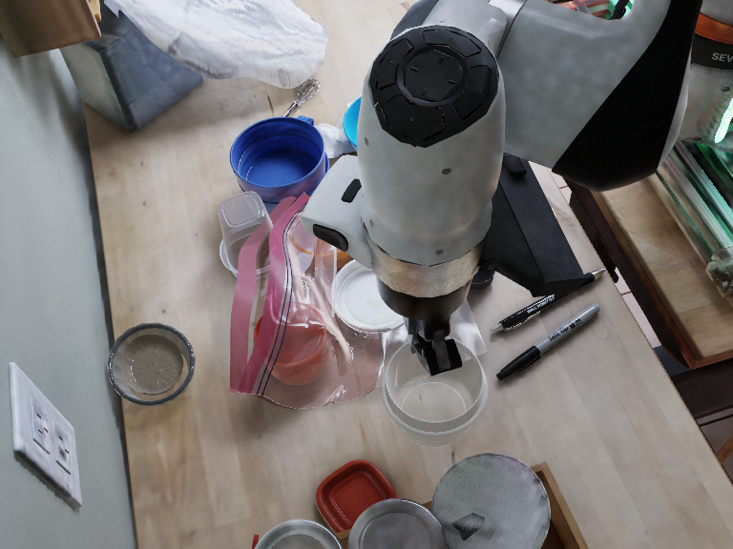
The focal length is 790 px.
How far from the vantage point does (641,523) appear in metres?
0.701

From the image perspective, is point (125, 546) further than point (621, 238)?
No

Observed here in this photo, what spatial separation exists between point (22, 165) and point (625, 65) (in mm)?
541

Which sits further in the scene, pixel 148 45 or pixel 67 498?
pixel 148 45

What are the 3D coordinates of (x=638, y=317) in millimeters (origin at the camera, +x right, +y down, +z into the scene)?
(639, 102, 1852)

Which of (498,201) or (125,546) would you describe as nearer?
(498,201)

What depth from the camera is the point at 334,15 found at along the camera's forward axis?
3.738ft

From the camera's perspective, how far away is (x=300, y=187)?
2.840ft

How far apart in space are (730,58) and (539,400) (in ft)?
1.433

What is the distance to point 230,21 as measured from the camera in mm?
992

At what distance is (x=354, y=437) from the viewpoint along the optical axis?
765mm

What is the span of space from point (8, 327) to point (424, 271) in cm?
29.9

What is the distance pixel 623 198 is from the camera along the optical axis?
0.977 m

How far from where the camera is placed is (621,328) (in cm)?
81.5

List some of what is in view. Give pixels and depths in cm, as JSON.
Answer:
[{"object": "small glass dish", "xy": [157, 368], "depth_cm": 81.5}, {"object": "dark blue cup", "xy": [271, 160], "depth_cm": 93.8}, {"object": "grey marker", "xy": [567, 330], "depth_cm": 80.5}]

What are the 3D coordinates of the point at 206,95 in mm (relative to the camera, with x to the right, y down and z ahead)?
(-215, -240, 1060)

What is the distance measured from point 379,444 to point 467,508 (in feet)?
0.656

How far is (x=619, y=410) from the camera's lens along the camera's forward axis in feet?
2.505
